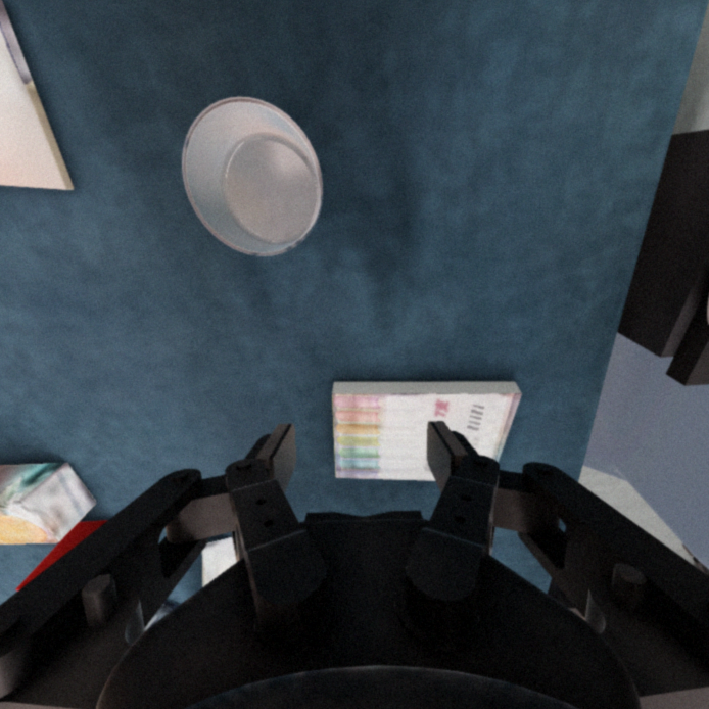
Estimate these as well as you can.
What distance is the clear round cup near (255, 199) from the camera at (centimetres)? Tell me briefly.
18.0 cm from the camera.

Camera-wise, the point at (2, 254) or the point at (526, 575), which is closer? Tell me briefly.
The point at (2, 254) is closer to the camera.

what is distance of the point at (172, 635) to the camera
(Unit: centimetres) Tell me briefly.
About 5.3 cm.

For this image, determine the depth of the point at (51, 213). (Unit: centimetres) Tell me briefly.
It's roughly 18.6 cm from the lens.

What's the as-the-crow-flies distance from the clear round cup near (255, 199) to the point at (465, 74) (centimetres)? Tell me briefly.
Best guess: 12.1 cm.

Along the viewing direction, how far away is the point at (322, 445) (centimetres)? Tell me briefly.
About 27.0 cm.

